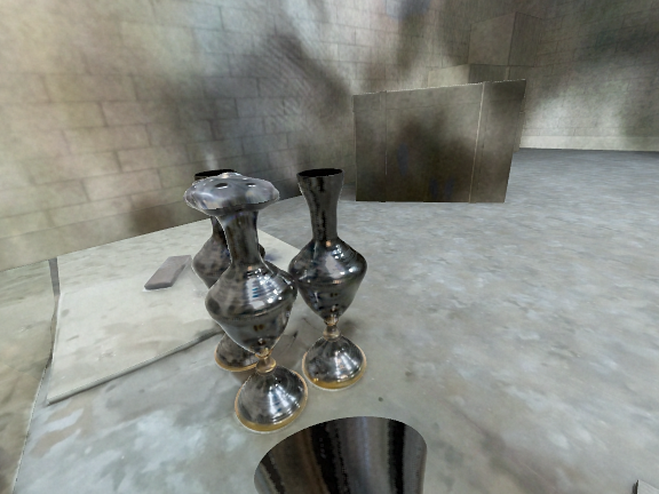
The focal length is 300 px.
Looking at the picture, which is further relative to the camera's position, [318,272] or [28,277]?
[28,277]

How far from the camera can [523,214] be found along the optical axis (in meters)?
1.12

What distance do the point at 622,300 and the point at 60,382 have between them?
1.04 metres

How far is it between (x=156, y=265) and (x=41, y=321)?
0.909 feet

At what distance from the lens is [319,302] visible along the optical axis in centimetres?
40.1

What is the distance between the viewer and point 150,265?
87.7 cm

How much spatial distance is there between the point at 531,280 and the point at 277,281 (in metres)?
0.63

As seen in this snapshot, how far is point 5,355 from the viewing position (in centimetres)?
55.4

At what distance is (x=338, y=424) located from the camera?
0.608 feet

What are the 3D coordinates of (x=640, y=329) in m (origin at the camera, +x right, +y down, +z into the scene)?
(0.541, 0.145, 0.541)

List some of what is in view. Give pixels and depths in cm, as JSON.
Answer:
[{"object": "shiny gold rimmed vase", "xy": [253, 289], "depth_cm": 33.2}, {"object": "small grey block", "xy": [176, 269], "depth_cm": 80.3}, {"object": "small vase", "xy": [343, 271], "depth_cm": 38.3}]

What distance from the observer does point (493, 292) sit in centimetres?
67.3

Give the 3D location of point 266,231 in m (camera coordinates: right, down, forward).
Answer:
(-0.239, -0.057, 1.120)

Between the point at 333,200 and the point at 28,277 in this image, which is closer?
the point at 333,200

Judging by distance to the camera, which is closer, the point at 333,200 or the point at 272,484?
the point at 272,484

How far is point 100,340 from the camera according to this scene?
0.58 metres

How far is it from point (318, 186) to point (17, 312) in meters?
0.83

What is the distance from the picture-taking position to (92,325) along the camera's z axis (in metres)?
0.62
